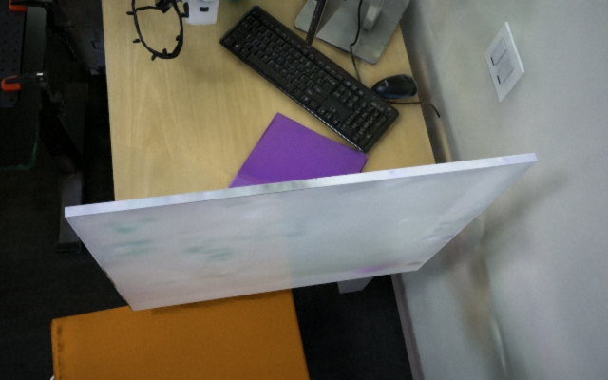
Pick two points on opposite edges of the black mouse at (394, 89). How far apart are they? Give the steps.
Real span ≈ 5.6 cm
Endpoints: (393, 75), (395, 98)
Span in the image = √((395 - 393)² + (98 - 75)²) = 23 px
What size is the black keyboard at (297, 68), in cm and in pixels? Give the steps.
Real span ≈ 44.9 cm
Endpoints: (236, 21), (383, 134)
Span in the image = √((383 - 236)² + (134 - 21)²) = 185 px
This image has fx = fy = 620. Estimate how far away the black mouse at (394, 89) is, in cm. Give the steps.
Distance from the camera = focal length × real span / span in the image = 620 × 5.6 / 23 = 151.0 cm
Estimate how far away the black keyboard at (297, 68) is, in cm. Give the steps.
Distance from the camera = focal length × real span / span in the image = 620 × 44.9 / 185 = 150.5 cm
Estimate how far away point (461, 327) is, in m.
1.58
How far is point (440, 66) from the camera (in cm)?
153.4
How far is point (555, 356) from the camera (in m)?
1.15
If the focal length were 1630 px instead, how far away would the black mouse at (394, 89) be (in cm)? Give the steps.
Distance from the camera = focal length × real span / span in the image = 1630 × 5.6 / 23 = 396.9 cm
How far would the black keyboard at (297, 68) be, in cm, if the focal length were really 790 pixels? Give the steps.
Distance from the camera = focal length × real span / span in the image = 790 × 44.9 / 185 = 191.7 cm
